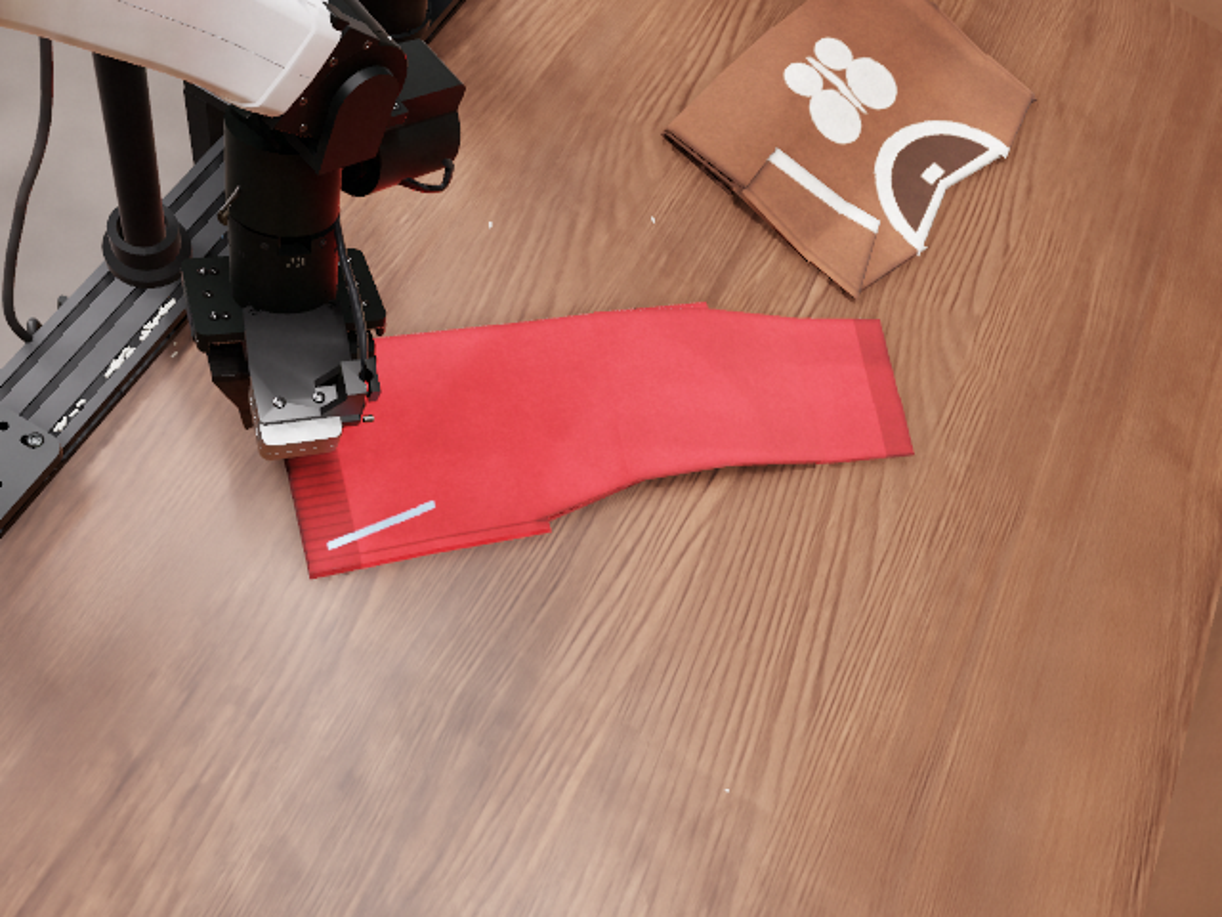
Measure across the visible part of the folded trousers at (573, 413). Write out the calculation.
True span ≈ 45.6 cm
Opposite edges: (286, 470), (887, 351)
Apparent span = √((887 − 286)² + (470 − 351)²) = 613 px
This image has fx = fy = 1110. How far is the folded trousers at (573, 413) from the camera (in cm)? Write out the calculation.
Depth = focal length × true span / apparent span = 1110 × 45.6 / 613 = 82.6 cm
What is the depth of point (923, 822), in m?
0.723
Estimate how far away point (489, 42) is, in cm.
88.8
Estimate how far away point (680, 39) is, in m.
0.942
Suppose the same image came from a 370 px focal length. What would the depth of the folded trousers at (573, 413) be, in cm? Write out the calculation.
Depth = focal length × true span / apparent span = 370 × 45.6 / 613 = 27.5 cm
